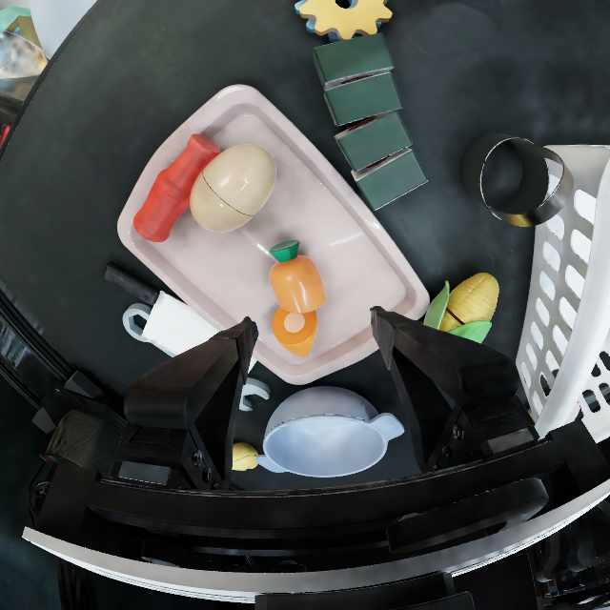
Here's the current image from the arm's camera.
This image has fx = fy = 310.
Operator: Which is nearer in depth, the blue toy pot at [360, 438] or the sushi slice at [347, 106]?
Robot: the sushi slice
Operator: When you look at this photo, can you tell me which of the two, the toy wrench at [131, 310] or the surface at [589, 184], is positioned farther away from the camera that took it?
Robot: the toy wrench at [131, 310]
Operator: How far is the surface at [357, 404] from me, looking through this camera? Round it.
Robot: roughly 10 in
Operator: Ranking the surface at [173, 176] and the surface at [447, 596] by distance from the camera, which comes out farther?
Robot: the surface at [173, 176]
Operator: Guess how far the surface at [586, 239] is from the lens. Round it.
Robot: roughly 7 in
Operator: between the surface at [302, 298] and the surface at [339, 47] which is further from camera
Robot: the surface at [302, 298]
Operator: How far is the sushi slice at [347, 106] away from the toy wrench at [131, 310]? Round it.
Robot: roughly 9 in
Operator: Please give distance of the blue toy pot at [360, 438] from the surface at [302, 298]. Round it.
Robot: roughly 8 in
